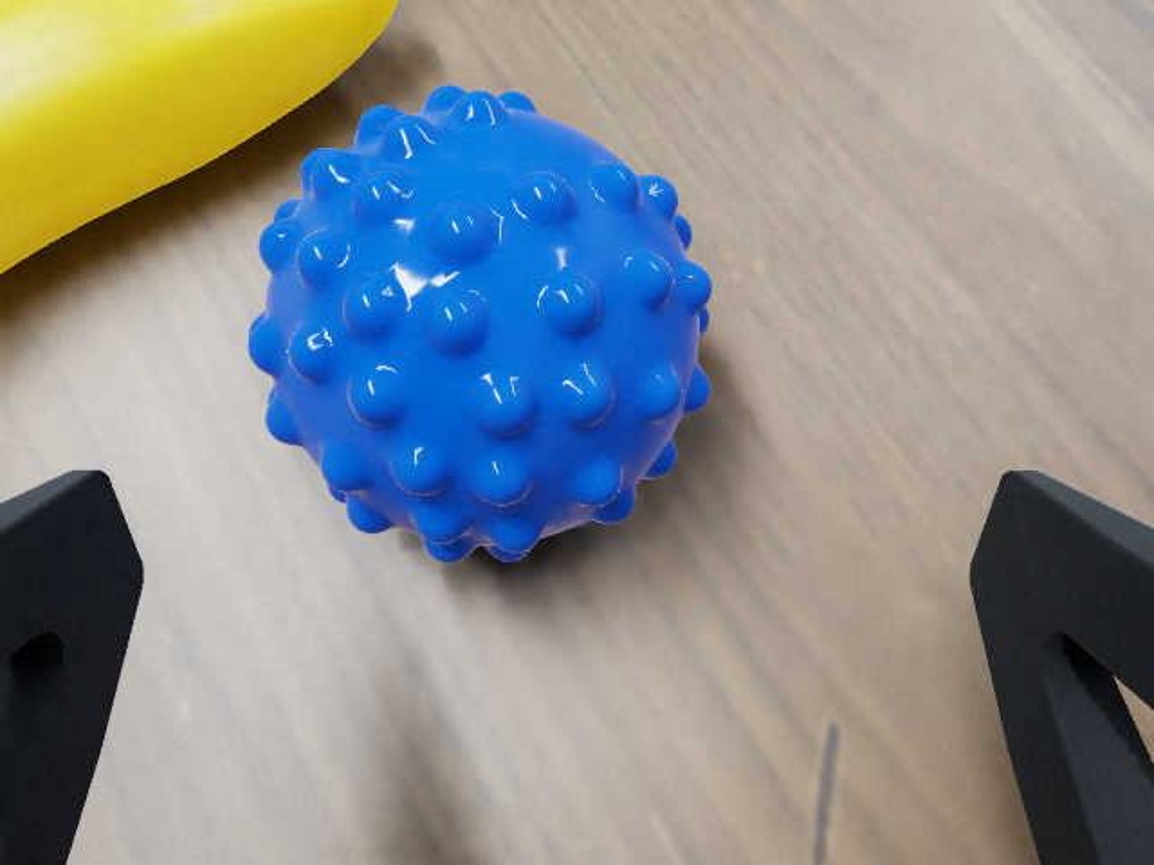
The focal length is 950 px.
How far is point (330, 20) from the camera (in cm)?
15.5
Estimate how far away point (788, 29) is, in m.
0.183
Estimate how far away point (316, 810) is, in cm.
13.8
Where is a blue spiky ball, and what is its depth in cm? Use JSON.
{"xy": [540, 354], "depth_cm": 10.4}
